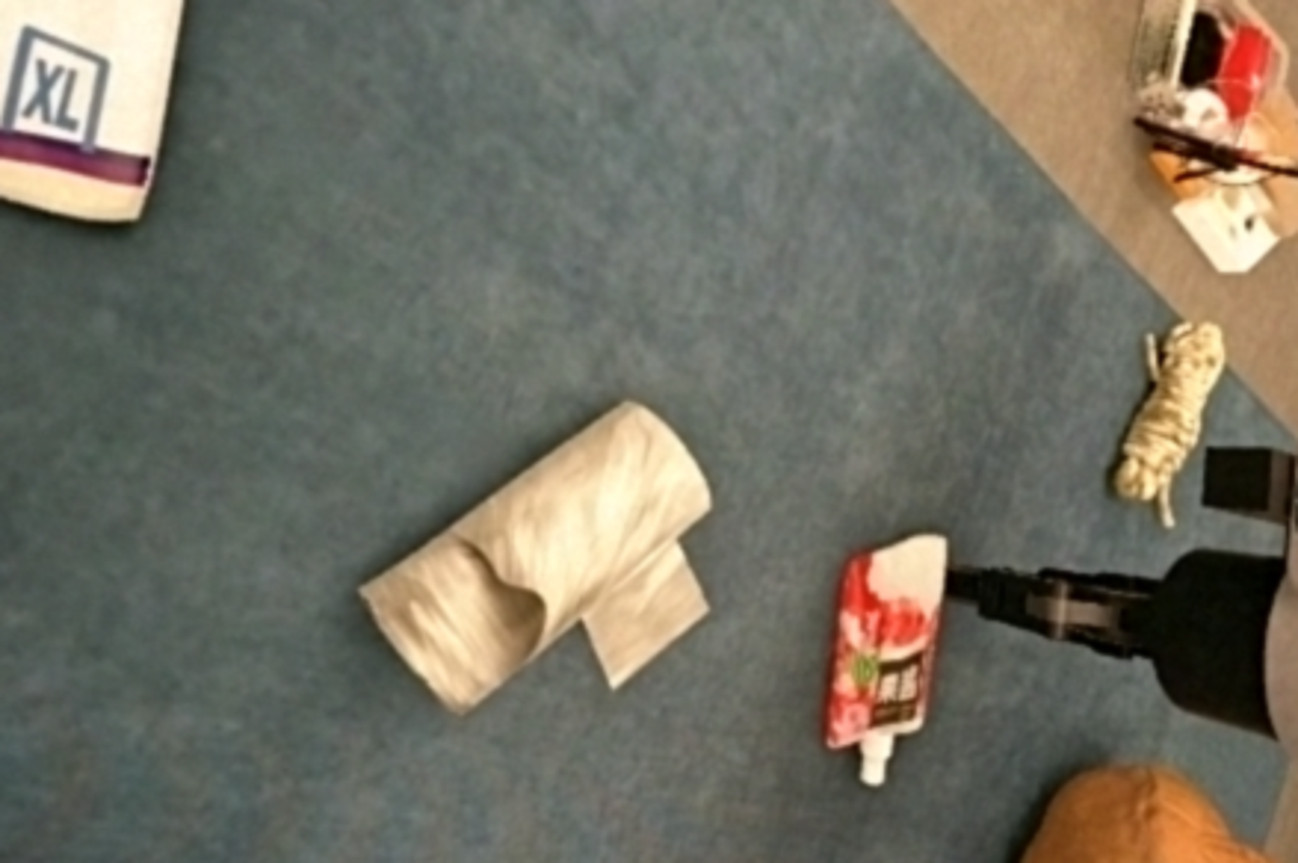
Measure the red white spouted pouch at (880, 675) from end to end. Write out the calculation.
Actual span ≈ 13.8 cm
Edges: (869, 756), (899, 544)
Apparent span = √((899 - 869)² + (756 - 544)²) = 214 px
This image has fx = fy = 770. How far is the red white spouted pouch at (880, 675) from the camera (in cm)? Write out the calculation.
Depth = focal length × actual span / apparent span = 770 × 13.8 / 214 = 49.7 cm
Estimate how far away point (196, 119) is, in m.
0.296
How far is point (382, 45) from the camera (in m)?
0.326
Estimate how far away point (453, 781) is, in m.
0.371
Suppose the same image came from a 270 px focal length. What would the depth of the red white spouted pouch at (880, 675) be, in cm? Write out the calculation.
Depth = focal length × actual span / apparent span = 270 × 13.8 / 214 = 17.4 cm
